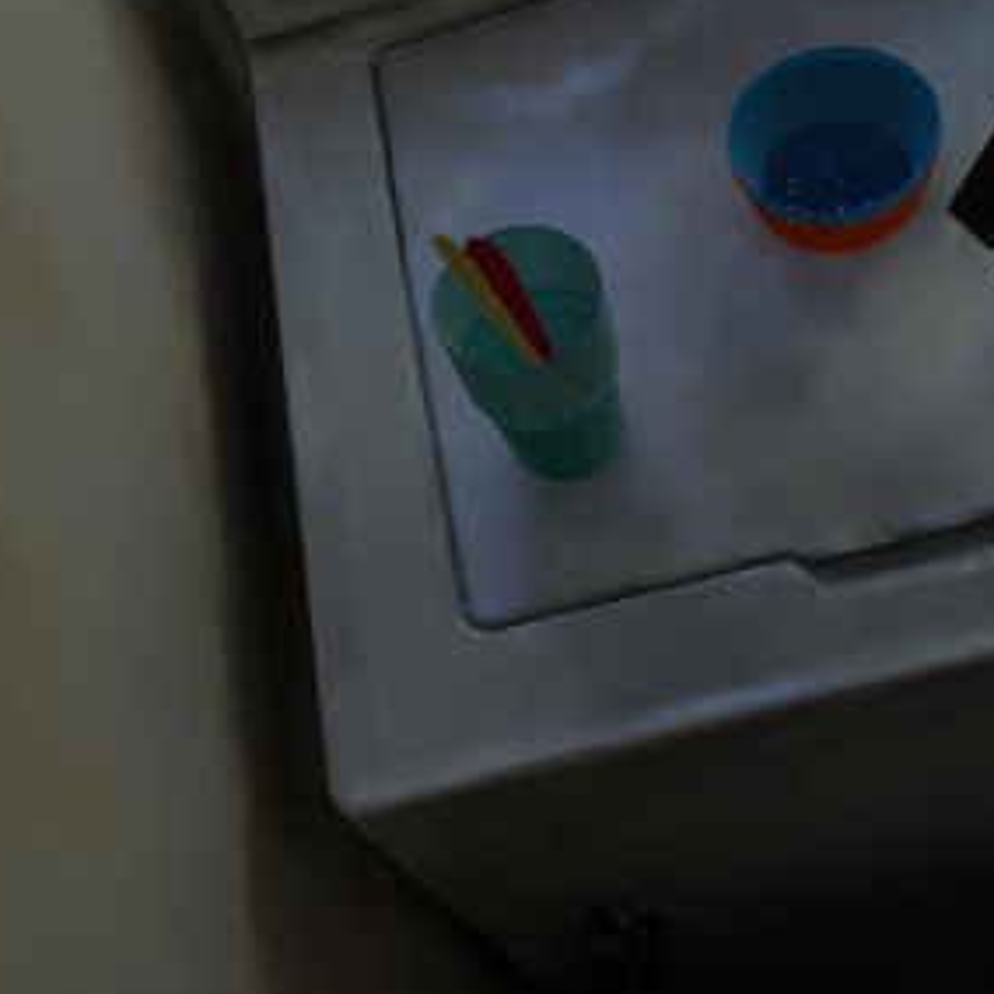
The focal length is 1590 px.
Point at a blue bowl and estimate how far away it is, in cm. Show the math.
Location: (838, 110)
Endpoints: (724, 134), (940, 134)
Size in the image = 940 - 724 = 216 px
Physical size ~ 12.1 cm
Depth = focal length * physical size / size in the image = 1590 * 12.1 / 216 = 89.1 cm
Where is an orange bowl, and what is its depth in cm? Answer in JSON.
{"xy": [848, 243], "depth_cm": 89.9}
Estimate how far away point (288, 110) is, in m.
1.072
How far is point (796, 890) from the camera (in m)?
1.120
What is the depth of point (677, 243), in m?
0.950
